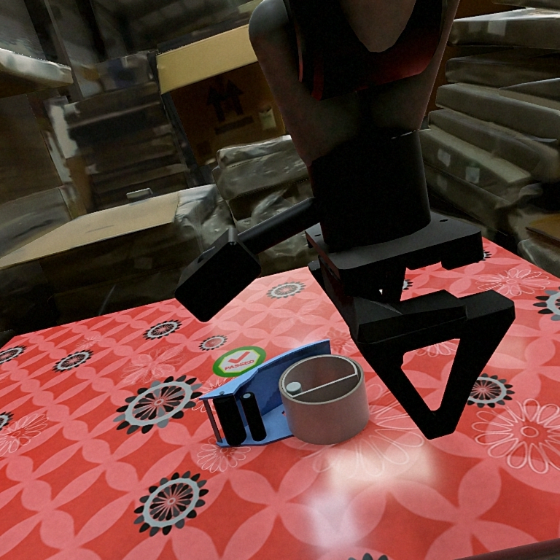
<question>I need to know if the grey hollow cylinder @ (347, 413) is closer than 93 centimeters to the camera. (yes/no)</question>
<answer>Yes</answer>
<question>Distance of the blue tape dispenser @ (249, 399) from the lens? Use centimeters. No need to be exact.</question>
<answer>~40 centimeters</answer>
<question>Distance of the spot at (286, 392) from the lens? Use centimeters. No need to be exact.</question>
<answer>~40 centimeters</answer>
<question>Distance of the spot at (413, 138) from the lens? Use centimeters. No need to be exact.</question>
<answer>~20 centimeters</answer>
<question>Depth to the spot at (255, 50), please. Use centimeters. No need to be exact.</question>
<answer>~17 centimeters</answer>
